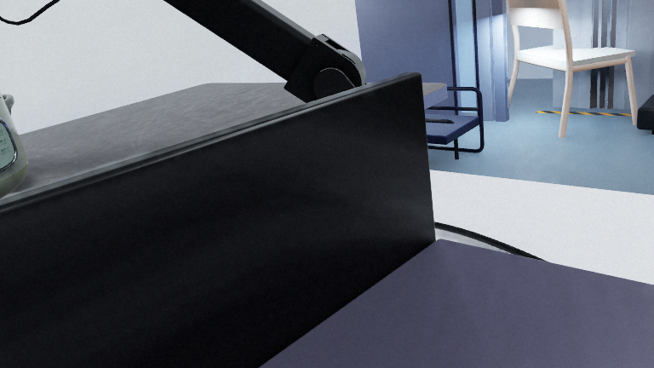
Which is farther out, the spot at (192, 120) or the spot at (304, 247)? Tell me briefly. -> The spot at (192, 120) is farther.
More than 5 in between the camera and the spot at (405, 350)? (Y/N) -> Y
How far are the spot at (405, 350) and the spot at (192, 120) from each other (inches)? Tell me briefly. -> About 33.8 in, straight-line.
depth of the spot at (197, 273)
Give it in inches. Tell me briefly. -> It's 9.0 in away.
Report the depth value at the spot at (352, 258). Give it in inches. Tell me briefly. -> Estimated at 11.9 in.
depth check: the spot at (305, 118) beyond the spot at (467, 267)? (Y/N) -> N
